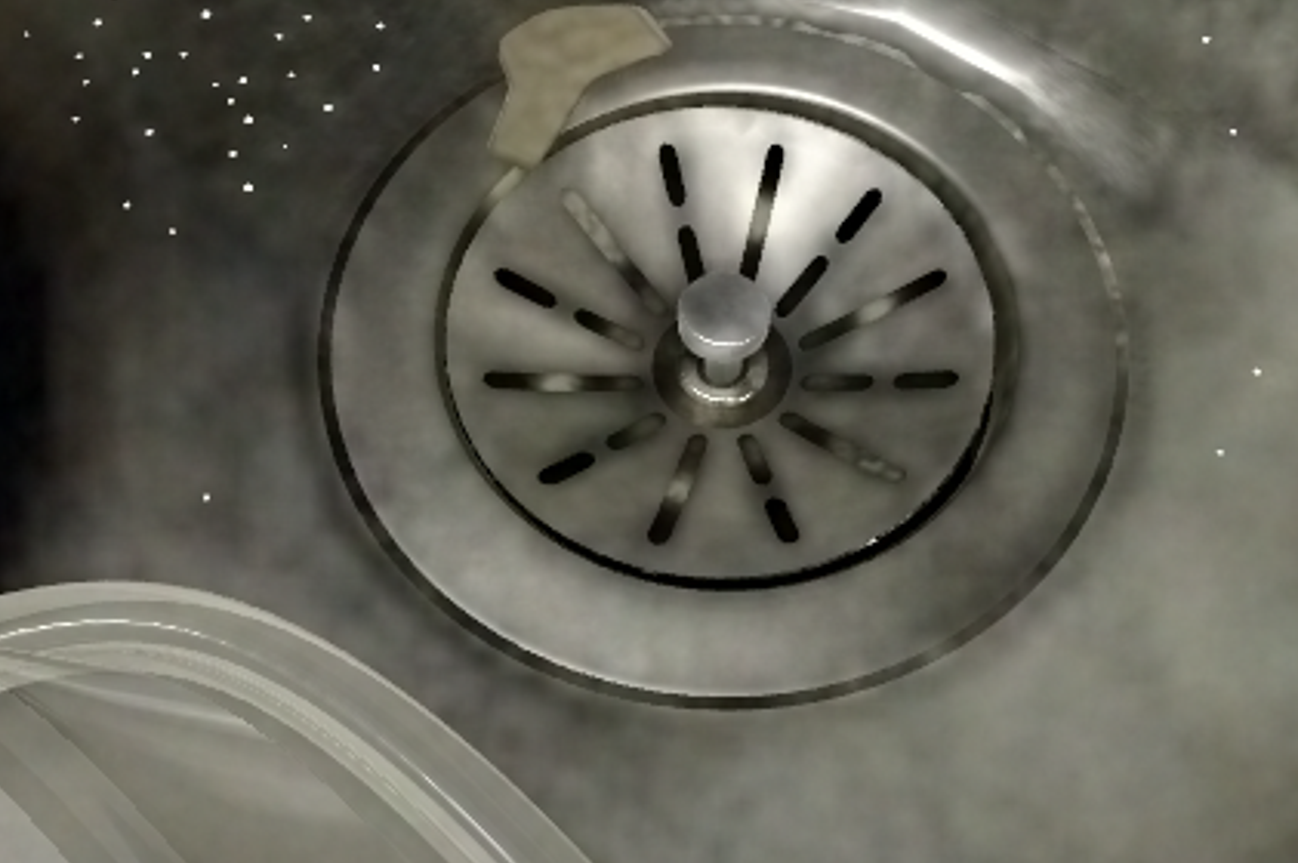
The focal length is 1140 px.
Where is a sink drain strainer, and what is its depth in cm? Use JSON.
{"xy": [704, 417], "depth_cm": 18.0}
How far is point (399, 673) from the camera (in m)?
0.138
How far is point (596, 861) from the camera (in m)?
0.129
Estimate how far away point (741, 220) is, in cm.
19.0
